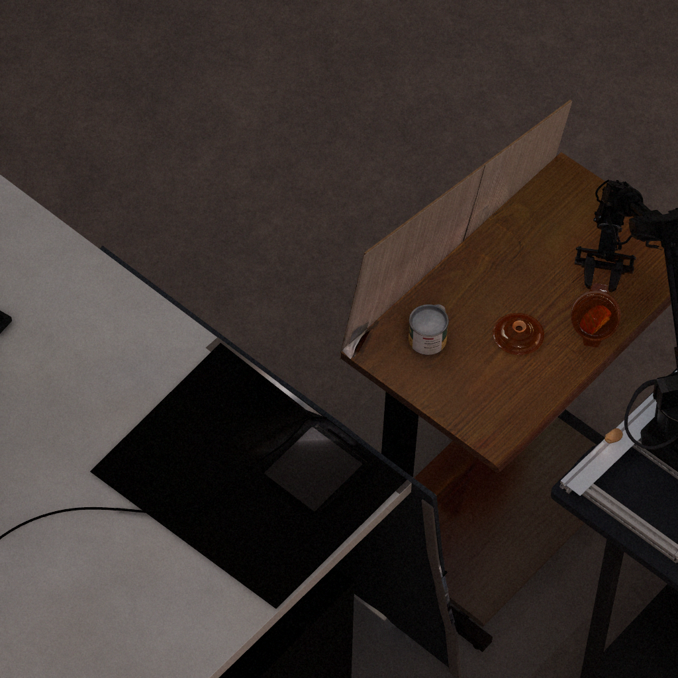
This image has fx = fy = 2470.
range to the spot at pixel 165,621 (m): 3.86
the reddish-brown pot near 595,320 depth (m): 4.15
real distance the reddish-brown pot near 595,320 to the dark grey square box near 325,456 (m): 0.52
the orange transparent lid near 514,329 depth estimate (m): 4.18
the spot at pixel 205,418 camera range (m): 4.08
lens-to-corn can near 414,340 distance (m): 4.16
